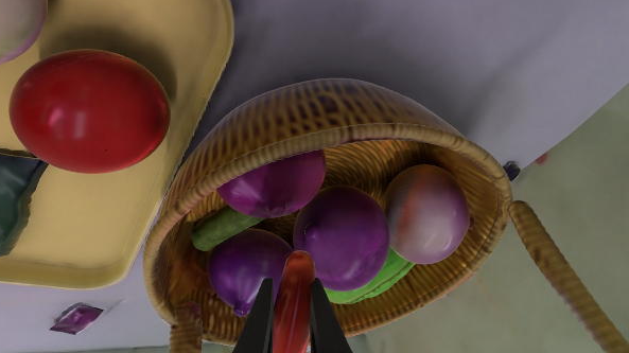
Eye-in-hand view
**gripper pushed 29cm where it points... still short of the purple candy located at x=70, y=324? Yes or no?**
no

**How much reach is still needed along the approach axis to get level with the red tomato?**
approximately 6.4cm

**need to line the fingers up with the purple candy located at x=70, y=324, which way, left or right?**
left

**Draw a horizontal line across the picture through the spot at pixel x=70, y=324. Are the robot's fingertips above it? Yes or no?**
yes

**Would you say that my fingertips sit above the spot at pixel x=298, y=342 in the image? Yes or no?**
yes

